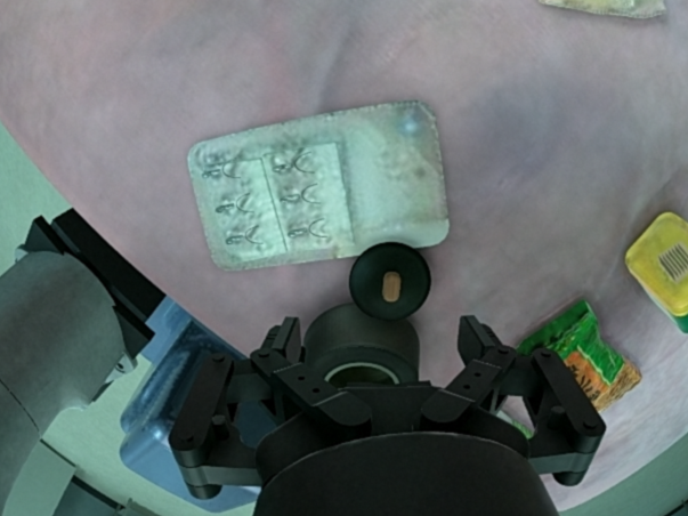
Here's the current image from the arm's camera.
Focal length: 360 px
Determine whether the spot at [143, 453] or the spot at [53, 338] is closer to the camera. the spot at [53, 338]
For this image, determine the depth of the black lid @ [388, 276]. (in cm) 24.3 centimeters
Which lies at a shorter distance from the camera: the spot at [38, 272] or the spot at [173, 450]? the spot at [173, 450]
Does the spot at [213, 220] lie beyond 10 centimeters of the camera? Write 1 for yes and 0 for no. 1
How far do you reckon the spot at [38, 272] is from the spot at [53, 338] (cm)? 7.1 centimeters
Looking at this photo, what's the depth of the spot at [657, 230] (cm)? 23.3 centimeters
